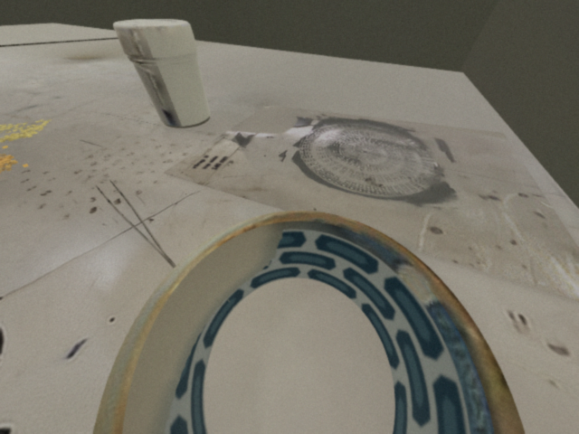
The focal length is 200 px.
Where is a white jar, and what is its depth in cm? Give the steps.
Position in the image: (185, 104)
Edges: (147, 93), (202, 82)
Size in pixels = sqrt((202 - 147)**2 + (93 - 82)**2) = 56 px
Actual size ~ 5.8 cm
Distance = focal length * actual size / size in pixels = 200 * 5.8 / 56 = 20.7 cm
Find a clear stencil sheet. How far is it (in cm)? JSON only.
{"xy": [469, 210], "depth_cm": 15.5}
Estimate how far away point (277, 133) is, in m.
0.23
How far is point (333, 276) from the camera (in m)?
0.10
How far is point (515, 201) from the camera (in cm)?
16.5
